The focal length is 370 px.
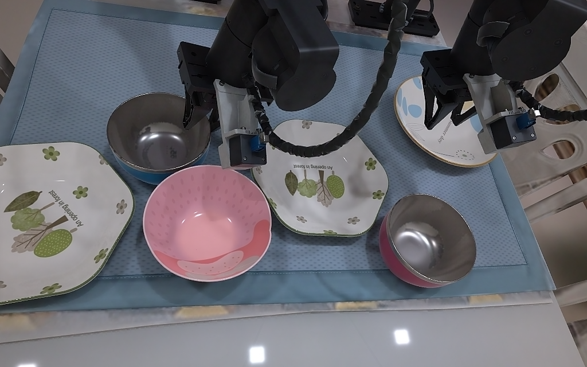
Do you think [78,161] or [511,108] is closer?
[511,108]

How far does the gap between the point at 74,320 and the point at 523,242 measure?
613mm

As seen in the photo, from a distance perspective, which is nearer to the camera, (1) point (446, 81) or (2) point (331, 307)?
(1) point (446, 81)

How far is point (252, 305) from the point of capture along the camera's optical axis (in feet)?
1.413

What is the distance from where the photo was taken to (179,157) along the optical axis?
19.41 inches

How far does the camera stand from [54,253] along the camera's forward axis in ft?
1.317

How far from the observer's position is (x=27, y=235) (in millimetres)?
404

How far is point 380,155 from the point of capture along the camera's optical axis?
23.28 inches

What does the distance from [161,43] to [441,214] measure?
1.666 feet

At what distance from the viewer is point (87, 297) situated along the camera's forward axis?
1.281 ft

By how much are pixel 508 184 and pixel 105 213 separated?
61.7 cm

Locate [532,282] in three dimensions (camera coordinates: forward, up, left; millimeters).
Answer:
(534, -144, -347)

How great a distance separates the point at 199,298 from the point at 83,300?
11.8 centimetres

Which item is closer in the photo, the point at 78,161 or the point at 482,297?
the point at 78,161

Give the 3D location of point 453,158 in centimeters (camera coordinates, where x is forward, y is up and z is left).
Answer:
(61.1, 4.1, -26.6)

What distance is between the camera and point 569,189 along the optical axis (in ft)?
2.122

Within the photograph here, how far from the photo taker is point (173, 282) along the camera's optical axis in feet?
1.372
